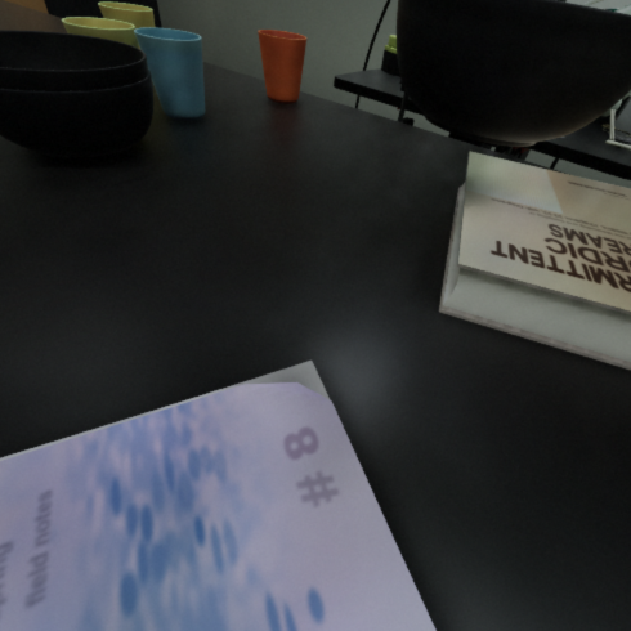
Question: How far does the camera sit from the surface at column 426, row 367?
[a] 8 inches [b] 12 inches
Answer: a

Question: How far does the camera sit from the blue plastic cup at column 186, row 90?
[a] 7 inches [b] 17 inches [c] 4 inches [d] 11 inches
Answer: b

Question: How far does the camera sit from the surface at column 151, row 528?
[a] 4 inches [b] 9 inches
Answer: a

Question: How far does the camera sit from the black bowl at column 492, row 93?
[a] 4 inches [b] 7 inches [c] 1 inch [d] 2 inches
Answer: b

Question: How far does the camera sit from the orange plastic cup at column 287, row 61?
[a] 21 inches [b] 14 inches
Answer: a

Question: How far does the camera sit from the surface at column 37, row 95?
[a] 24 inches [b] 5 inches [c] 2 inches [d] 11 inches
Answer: d

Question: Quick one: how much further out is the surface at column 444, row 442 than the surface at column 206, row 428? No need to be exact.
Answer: 1 inch

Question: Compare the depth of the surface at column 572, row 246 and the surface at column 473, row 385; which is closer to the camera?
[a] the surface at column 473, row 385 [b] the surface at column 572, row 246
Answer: a

